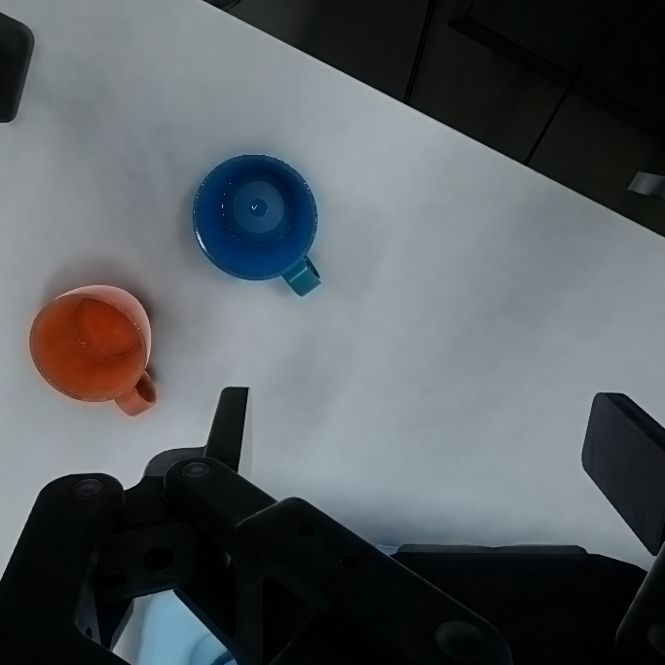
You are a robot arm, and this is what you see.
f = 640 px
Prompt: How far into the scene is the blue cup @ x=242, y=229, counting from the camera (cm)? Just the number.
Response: 33.9

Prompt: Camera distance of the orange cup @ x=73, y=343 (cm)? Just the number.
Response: 34.8

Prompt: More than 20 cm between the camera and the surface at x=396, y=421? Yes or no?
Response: Yes

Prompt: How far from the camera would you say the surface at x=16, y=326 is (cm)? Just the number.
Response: 35.1

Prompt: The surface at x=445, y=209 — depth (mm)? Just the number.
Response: 346

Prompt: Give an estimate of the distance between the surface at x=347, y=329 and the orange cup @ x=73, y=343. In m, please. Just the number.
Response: 0.154

